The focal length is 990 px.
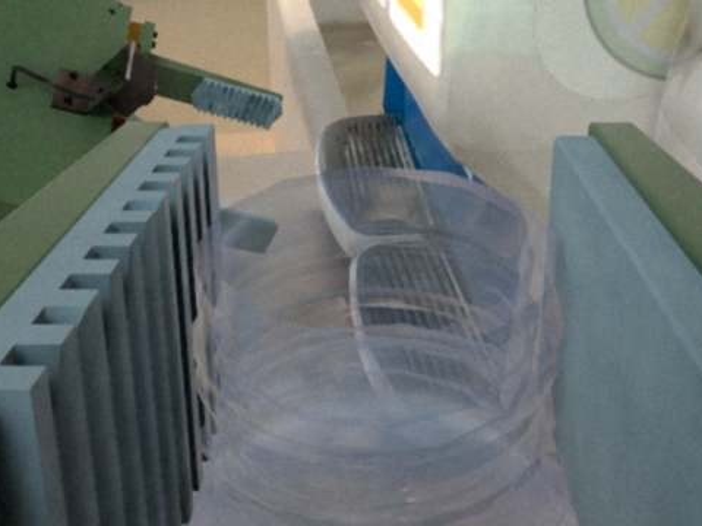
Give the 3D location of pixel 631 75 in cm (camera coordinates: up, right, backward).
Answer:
(12.3, 18.3, -64.3)

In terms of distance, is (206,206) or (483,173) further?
(483,173)

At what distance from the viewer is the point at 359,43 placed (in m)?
1.696

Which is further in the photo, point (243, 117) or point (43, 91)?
point (243, 117)

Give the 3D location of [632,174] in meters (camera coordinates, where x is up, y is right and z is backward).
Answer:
(0.006, 0.019, -0.066)

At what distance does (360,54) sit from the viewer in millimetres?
1657

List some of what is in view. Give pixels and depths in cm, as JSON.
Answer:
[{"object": "drip tray", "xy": [332, 139], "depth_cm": 119.6}]

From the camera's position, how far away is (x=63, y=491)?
4.5cm

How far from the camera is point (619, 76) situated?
64.2 centimetres

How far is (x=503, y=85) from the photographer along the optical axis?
0.634m

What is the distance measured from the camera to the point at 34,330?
4.4 centimetres

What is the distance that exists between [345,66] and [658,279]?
160.3 centimetres

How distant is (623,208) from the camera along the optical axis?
0.200 feet

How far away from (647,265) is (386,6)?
28.14 inches

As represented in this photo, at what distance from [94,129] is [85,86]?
26 mm

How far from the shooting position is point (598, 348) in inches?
2.41

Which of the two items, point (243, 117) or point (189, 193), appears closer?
point (189, 193)
